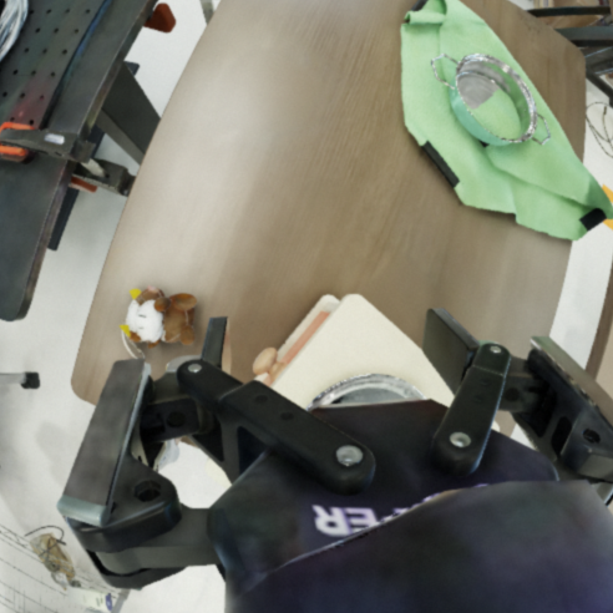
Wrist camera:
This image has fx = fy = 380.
### Could you estimate how far point x=274, y=121 is from the camera?
12.8 inches.

### Could you estimate how far the silver pot near x=490, y=77 is from the camera?
13.3 inches.

### Could you estimate how far point x=459, y=409 is from the camera?
3.4 inches.

### Could you estimate how far point x=558, y=297 is from the camera?
14.3 inches.

### Could you estimate how far point x=214, y=142 is from the camera?
12.6 inches.

